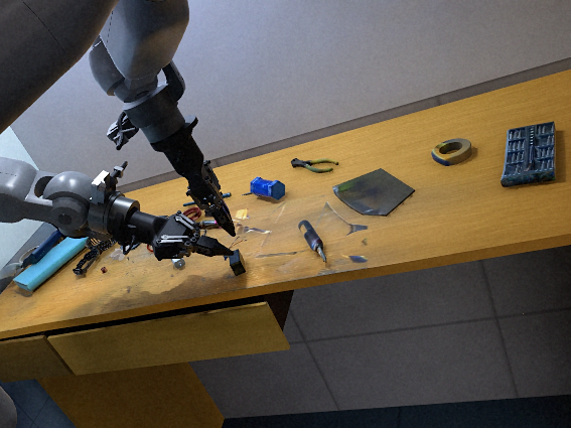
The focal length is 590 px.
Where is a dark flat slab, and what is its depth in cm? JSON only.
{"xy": [380, 185], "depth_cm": 99.5}
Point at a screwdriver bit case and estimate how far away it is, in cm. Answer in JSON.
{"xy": [535, 150], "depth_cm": 87.4}
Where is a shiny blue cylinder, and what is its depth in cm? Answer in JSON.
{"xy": [262, 186], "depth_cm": 112.1}
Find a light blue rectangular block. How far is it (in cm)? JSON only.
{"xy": [57, 262], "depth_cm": 124.8}
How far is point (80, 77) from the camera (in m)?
1.319
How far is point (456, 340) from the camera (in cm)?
151.2
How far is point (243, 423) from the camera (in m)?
1.909
